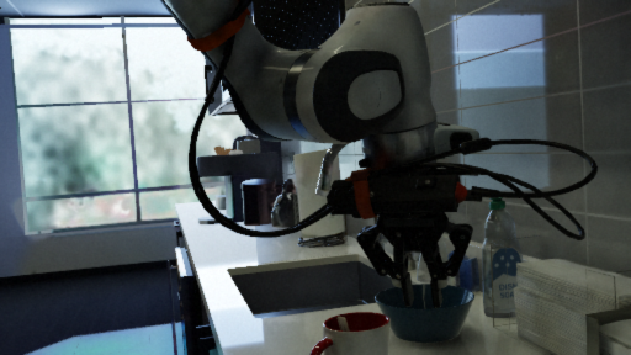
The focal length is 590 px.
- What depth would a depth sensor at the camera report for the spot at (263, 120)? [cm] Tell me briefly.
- Close to 62.2 cm.
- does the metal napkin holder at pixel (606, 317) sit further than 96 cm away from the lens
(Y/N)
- N.
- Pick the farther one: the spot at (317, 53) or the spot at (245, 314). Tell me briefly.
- The spot at (245, 314) is further.
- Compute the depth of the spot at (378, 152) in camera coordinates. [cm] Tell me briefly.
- 63.4 cm.
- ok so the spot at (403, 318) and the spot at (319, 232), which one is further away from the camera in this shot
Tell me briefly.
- The spot at (319, 232), I'd say.
